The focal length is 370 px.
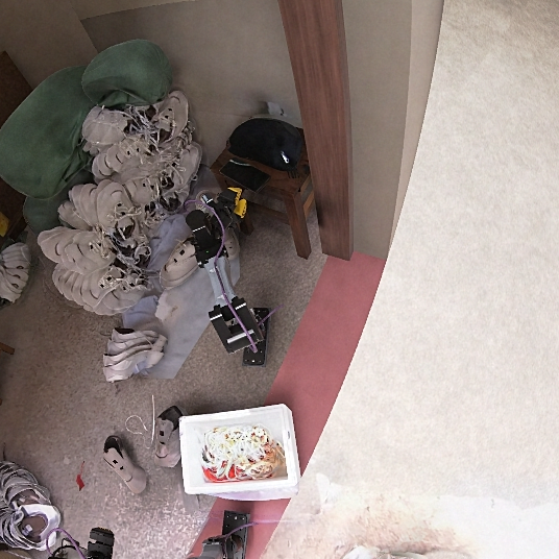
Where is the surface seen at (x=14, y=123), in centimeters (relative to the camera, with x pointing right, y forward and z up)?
(-95.0, 101.0, 54.5)

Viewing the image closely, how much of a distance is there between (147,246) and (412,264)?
1.088m

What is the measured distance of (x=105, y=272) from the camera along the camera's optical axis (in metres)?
1.320

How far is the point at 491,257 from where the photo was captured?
4.673 ft

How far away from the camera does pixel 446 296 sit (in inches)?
53.45

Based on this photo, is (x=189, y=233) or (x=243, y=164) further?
(x=189, y=233)

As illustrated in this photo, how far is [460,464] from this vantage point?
1128 mm

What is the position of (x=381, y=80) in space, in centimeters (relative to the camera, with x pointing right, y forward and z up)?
(23.1, 71.7, 43.0)

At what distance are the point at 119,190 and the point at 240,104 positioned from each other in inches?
22.16

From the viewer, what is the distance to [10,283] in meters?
1.567

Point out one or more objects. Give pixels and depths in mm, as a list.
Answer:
- phone (237,174): 1147 mm
- large green sack (41,143): 1050 mm

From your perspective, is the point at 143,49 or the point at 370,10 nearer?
the point at 370,10

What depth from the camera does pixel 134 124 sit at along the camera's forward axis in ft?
4.131

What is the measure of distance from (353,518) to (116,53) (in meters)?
1.707

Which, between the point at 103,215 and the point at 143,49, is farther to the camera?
the point at 103,215

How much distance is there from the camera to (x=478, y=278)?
1387mm

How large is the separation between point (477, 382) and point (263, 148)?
1.142m

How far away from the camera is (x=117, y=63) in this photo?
37.03 inches
